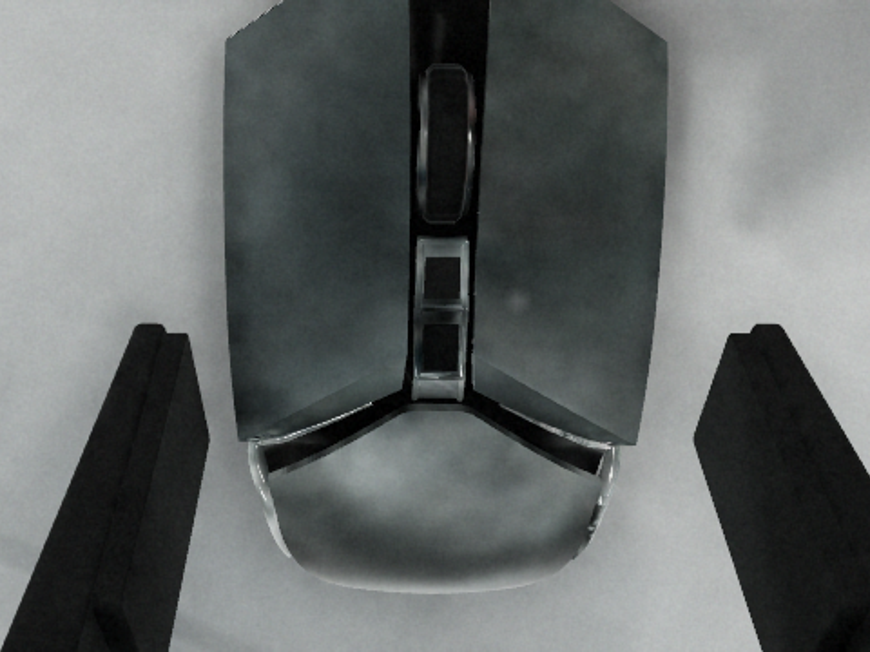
In this image, the depth of the black computer mouse @ (463, 278) is roughly 4.8 inches.
The remaining forward travel before the fingers are even with pixel (323, 24) is 1.0 inches.
Measured along the approach axis, the fingertips are short of pixel (464, 17) by 1.2 inches.
The distance from the fingertips to pixel (274, 167) is 1.6 inches.
With respect to the gripper tips, the lateral displacement of pixel (323, 24) is 0.7 inches to the left.
